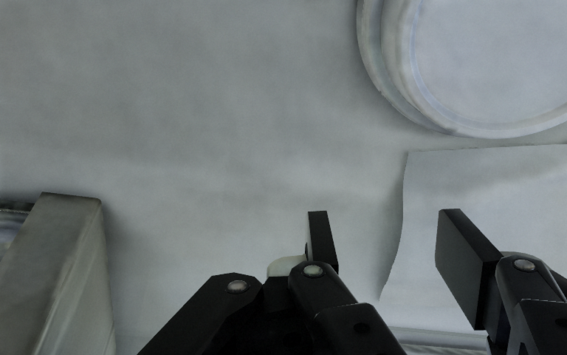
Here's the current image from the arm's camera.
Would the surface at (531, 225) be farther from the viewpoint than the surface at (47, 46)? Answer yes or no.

yes

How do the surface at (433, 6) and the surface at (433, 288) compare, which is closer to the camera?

surface at (433, 6)

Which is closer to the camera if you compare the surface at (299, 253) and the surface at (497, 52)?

surface at (497, 52)

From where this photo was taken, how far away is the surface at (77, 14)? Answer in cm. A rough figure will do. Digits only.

16

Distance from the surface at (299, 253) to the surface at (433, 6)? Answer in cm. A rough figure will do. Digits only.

12

